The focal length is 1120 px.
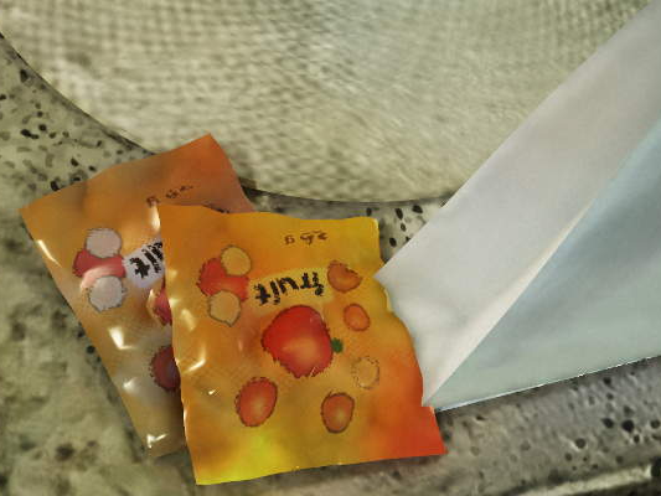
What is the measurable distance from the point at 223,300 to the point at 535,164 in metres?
0.141

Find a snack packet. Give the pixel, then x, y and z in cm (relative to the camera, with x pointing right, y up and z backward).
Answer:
(324, 377), at (-0.2, -5.0, -42.8)

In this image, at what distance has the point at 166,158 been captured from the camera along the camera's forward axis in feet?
1.530

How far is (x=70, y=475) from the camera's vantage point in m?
0.417

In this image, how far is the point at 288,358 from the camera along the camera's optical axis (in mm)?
422

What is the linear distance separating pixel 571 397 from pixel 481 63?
0.167 meters

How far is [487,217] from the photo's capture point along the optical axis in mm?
374

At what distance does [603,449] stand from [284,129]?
0.635 ft

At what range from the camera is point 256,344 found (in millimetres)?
425

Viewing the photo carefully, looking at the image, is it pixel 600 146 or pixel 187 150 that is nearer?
pixel 600 146

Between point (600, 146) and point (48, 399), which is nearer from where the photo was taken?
point (600, 146)

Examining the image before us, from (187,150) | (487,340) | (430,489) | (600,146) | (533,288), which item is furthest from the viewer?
(187,150)

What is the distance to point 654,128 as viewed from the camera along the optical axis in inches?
10.52

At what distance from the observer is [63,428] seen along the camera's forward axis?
1.392 feet

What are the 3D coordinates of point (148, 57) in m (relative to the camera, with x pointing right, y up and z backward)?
(-0.082, 0.085, -0.502)

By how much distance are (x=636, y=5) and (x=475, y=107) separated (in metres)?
0.116

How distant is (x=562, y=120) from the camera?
313 millimetres

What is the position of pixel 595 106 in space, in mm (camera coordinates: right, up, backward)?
(72, 39, -303)
